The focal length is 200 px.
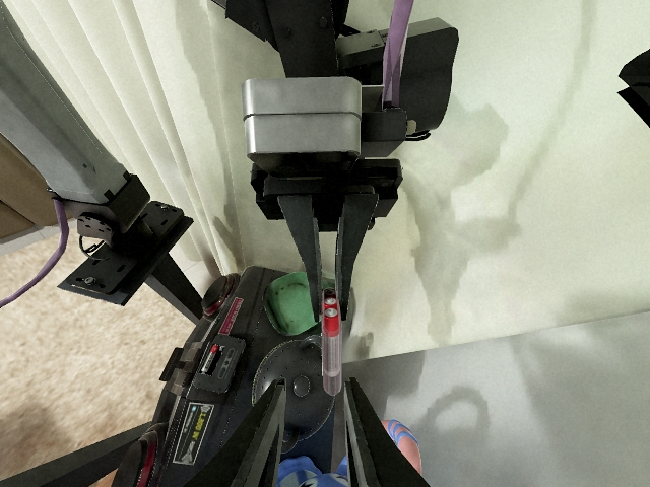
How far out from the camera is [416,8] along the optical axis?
0.186 meters

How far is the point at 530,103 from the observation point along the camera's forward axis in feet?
0.646

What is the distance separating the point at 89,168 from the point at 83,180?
1.5 cm

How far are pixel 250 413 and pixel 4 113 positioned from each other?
32.8 centimetres

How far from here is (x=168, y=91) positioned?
0.324 metres

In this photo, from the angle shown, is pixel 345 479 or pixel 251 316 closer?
pixel 345 479

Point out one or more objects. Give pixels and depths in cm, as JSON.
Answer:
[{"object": "dark grey box", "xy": [228, 348], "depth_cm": 38.2}]

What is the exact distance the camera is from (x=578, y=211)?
0.481ft

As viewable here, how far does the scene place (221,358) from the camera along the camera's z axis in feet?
1.219

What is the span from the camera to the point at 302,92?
6.4cm

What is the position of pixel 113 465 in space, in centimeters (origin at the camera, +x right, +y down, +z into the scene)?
(-55.1, 57.8, 52.2)

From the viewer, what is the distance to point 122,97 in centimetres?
52.2

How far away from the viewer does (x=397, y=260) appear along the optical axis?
1.287ft

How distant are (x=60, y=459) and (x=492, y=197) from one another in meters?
0.913

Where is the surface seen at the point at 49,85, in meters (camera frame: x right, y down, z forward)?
(-0.255, -0.146, 0.186)

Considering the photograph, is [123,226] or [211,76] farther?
[123,226]

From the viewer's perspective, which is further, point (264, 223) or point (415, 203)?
point (264, 223)

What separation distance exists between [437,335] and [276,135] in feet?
0.868
